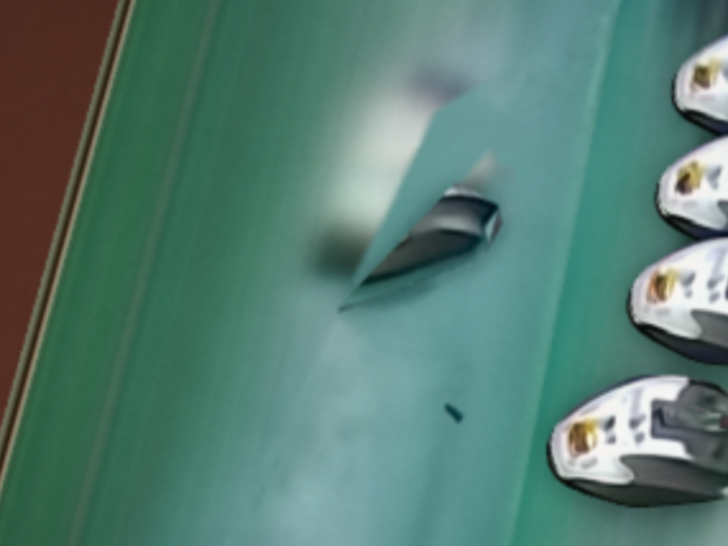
What distance is pixel [690, 468] from the camera at? Round it.
approx. 2.3 m

From this vantage point, how far off is pixel [632, 486]? Round it.
approx. 2.3 m

What's the camera depth reading for pixel [688, 445]? Round it.
approx. 2.3 m

Are the camera and pixel [606, 468] separated by more than 4 m?
no

Depth to pixel [616, 424], please. Round it.
approx. 2.3 m

I need to know: is pixel [553, 452] over 5 m from the camera?
no

